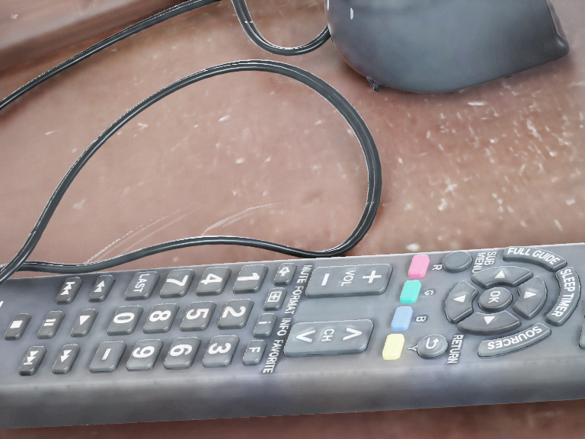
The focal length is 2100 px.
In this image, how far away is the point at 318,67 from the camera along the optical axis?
2.264ft

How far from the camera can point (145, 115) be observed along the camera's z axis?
0.697 meters

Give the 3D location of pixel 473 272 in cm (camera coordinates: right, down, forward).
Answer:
(4.6, 1.4, 53.7)

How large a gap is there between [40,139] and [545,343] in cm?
25.2

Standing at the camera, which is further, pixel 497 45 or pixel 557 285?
pixel 497 45

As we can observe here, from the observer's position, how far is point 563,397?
19.90 inches

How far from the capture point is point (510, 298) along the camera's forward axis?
0.522 m

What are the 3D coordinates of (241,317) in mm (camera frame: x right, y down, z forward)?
(-13, 25, 545)

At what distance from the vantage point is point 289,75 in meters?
0.636

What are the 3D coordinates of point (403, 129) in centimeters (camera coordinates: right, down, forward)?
(3.4, -2.8, 64.5)

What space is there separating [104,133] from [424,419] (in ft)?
0.469

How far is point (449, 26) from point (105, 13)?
15.8cm

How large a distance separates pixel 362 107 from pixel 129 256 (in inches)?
4.61

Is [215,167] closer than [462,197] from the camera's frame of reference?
No

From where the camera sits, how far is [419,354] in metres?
0.515

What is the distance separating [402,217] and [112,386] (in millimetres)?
112

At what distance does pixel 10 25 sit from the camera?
74.6cm

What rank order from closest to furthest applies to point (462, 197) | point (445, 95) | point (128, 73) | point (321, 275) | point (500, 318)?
point (500, 318) → point (321, 275) → point (462, 197) → point (445, 95) → point (128, 73)

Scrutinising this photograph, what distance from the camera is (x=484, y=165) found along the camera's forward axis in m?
0.618

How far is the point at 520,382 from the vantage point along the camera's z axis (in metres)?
0.505

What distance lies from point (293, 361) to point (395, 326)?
2.7cm

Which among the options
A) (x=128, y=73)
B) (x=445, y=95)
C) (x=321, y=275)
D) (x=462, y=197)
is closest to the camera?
(x=321, y=275)

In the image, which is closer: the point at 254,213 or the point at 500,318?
the point at 500,318
